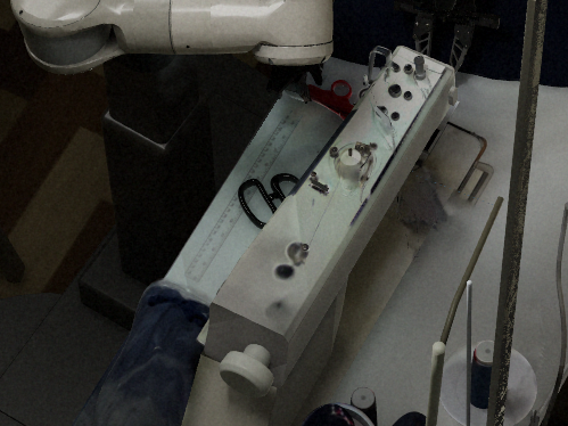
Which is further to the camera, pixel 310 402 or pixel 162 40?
pixel 310 402

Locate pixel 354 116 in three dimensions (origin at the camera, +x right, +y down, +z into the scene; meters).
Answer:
(0.093, -0.126, 4.093)

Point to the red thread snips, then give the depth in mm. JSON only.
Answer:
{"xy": [324, 97], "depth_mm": 4353}

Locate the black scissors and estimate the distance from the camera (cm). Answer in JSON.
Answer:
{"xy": [266, 197], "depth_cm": 427.7}

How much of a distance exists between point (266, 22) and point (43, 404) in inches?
49.28

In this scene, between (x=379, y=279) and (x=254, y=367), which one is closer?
(x=254, y=367)

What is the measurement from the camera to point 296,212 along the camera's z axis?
403.0cm

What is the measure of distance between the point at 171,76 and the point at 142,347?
1.303 ft

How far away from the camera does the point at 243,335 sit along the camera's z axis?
13.075 feet

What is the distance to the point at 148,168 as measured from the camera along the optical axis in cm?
449.3

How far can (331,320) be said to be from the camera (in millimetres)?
4114

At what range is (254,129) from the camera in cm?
509.4

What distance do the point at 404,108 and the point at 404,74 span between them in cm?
5.2

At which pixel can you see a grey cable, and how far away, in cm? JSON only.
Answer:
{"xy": [561, 243], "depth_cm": 395.9}

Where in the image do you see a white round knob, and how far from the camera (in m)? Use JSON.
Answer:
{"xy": [243, 377], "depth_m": 3.953}

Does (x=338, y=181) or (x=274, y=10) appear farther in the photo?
(x=338, y=181)

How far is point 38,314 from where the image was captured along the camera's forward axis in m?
4.949

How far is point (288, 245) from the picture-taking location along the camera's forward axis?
13.149 feet

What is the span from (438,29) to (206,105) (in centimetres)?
35.4

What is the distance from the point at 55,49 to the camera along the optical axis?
384.9 cm

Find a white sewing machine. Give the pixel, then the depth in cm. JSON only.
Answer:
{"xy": [311, 240], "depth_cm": 401.0}

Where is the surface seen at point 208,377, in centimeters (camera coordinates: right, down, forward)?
(-9.8, 21.4, 404.9)
